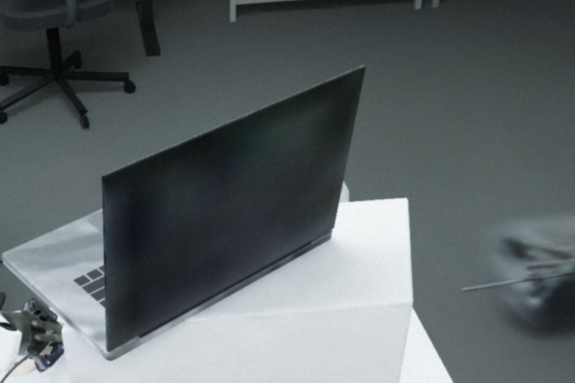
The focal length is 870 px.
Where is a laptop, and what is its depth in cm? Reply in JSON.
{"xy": [272, 213], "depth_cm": 104.2}
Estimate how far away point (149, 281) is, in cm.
95.3
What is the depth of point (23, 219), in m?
3.086
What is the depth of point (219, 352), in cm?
108.0
